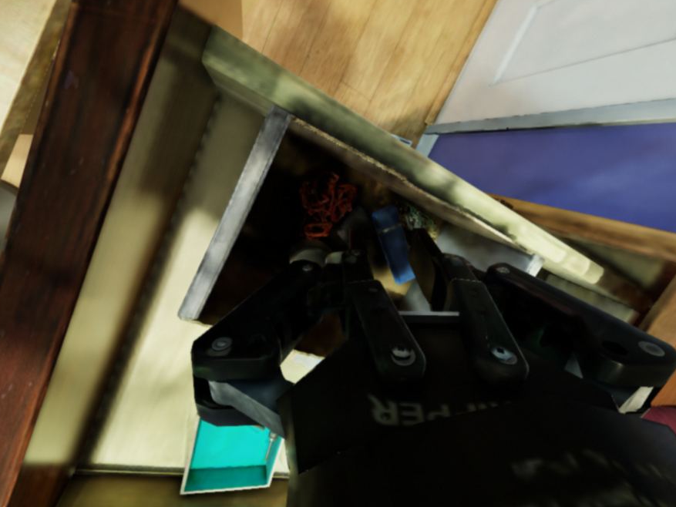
camera to pixel [406, 0] distance pls
A. 192.9cm
B. 104.4cm
C. 56.5cm
D. 356.5cm
Answer: B
Of the blue lighter at [388, 235] and pixel [660, 144], which has the smaller depth?
A. pixel [660, 144]
B. the blue lighter at [388, 235]
Answer: B
Guess how far pixel [415, 162] is from the lens.
A. 13.3cm
B. 19.9cm
C. 6.0cm
D. 8.9cm
Answer: A
Estimate how far from the lens pixel [12, 438] is.
A. 13.4cm
B. 8.5cm
C. 21.2cm
D. 33.5cm
Answer: B
